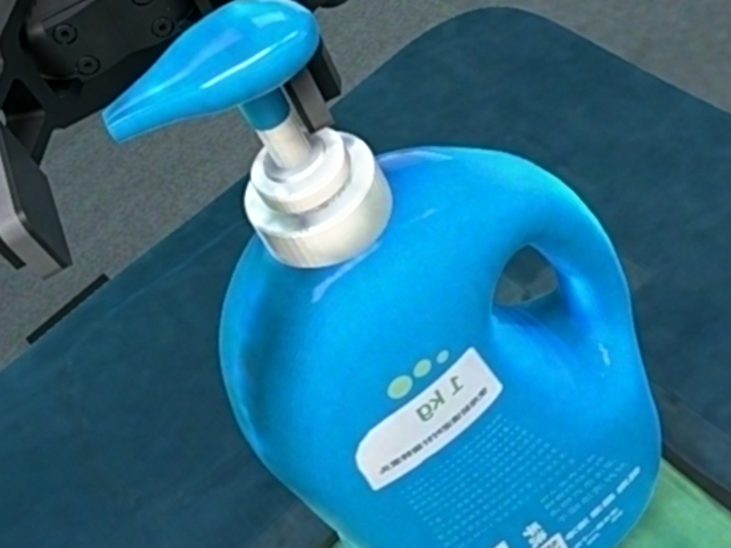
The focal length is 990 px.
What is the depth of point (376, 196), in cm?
25.4
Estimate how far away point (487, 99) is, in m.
0.69
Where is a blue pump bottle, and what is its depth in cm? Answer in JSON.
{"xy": [435, 510], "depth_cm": 30.8}
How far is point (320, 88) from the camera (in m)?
0.24
